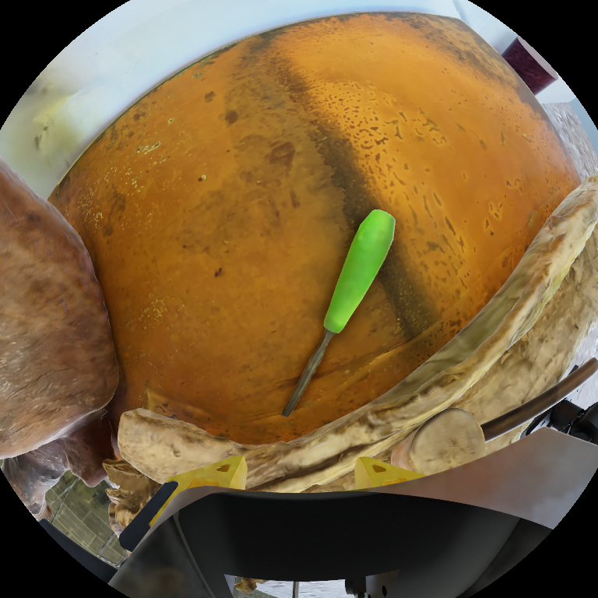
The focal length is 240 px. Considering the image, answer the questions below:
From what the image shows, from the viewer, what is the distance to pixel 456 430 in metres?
0.121

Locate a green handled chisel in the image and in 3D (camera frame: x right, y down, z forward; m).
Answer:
(373, 243), at (0.065, -0.049, 0.197)

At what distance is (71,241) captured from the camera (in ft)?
0.613

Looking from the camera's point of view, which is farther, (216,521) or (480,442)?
(480,442)

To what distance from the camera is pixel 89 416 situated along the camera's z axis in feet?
0.693

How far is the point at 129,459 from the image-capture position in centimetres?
16.1

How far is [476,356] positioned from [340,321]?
0.405 feet

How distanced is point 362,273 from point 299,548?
0.205 meters

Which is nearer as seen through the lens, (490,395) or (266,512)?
(266,512)

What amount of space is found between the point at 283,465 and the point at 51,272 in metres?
0.299

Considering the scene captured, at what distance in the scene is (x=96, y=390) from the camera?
0.202 metres

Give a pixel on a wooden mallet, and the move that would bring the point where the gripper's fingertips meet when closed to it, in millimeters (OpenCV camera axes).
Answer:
[447,438], offset (101, 17, 27)

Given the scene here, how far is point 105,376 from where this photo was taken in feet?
0.736

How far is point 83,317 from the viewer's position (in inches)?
7.97

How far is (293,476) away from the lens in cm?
16.1

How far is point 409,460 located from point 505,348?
0.102 m

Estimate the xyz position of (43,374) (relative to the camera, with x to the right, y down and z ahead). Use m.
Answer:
(-0.265, 0.079, 0.133)

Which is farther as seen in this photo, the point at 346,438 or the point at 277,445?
the point at 277,445

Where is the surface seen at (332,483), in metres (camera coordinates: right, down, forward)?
(0.042, 0.231, 0.232)
